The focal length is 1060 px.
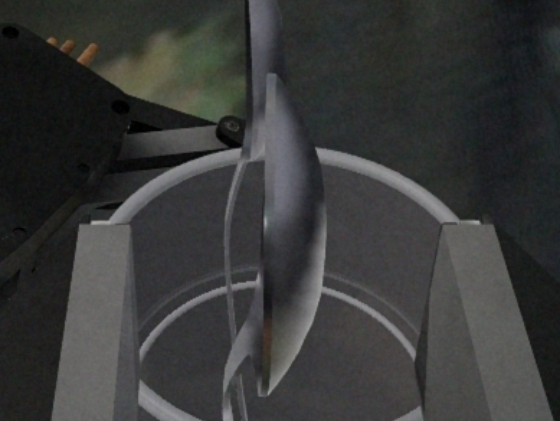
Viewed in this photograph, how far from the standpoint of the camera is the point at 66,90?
25.7cm

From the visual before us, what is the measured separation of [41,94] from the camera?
253 millimetres

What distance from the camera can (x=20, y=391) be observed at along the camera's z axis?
0.347ft

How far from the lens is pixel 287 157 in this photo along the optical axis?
115 millimetres

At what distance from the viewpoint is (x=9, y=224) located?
0.752ft

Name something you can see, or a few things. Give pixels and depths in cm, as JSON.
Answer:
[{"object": "metal spoon", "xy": [305, 224], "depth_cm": 11.9}]

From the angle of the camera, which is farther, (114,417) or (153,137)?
(153,137)

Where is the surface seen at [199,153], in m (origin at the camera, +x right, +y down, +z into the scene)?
(-0.022, -0.015, 0.284)

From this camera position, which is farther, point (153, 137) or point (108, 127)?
point (153, 137)

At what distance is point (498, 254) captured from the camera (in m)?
0.12

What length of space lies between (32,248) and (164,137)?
59 millimetres

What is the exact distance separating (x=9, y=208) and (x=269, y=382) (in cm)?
11.7

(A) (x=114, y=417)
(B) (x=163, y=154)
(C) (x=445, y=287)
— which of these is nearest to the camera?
(A) (x=114, y=417)

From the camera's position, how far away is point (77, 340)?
110mm

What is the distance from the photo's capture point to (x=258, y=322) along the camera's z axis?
0.16 m

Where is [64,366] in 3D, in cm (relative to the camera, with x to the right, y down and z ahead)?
(-2.2, 1.6, 10.8)
